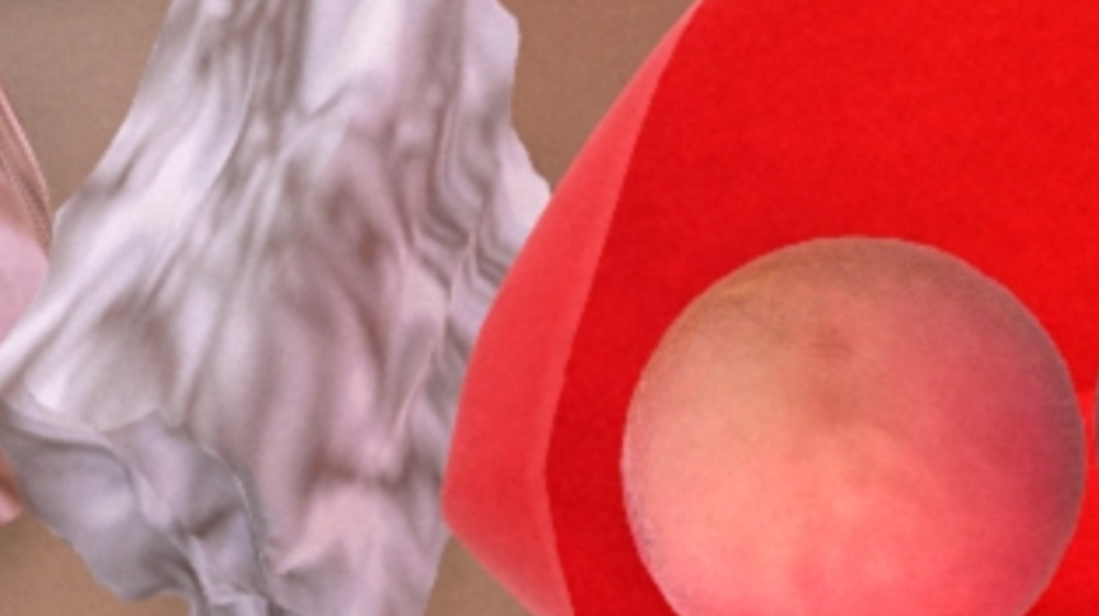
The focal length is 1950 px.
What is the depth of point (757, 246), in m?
0.332
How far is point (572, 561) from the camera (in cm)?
32.2
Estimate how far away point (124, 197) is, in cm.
31.5
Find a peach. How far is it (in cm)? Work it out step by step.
Pixel: (939, 456)
Edges: (620, 463), (1084, 463)
Size in pixels = 1084 − 620 = 464 px
Physical size ≈ 6.5 cm
Distance = focal length × physical size ÷ size in pixels = 1950 × 6.5 ÷ 464 = 27.3 cm
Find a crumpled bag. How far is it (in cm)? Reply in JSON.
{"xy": [257, 187], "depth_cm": 30.5}
